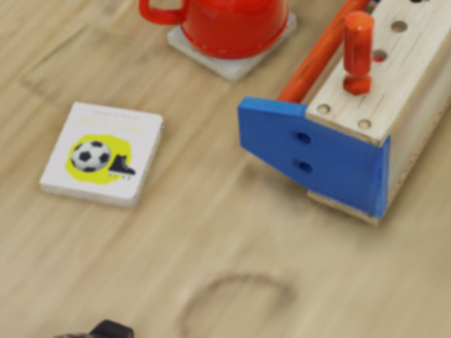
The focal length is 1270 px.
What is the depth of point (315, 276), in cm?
108.8
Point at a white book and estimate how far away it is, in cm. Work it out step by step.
Pixel: (83, 161)
Edges: (55, 145), (150, 162)
Span in the image = sqrt((150 - 55)^2 + (162 - 145)^2) = 97 px
Real span: about 9.2 cm
Distance from the camera = focal length * real span / span in the image = 1270 * 9.2 / 97 = 120.5 cm
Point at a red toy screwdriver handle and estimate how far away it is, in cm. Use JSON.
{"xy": [354, 66], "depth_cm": 104.2}
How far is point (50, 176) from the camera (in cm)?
115.7
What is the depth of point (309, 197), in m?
1.144
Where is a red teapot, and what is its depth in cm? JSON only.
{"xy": [217, 22], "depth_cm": 121.2}
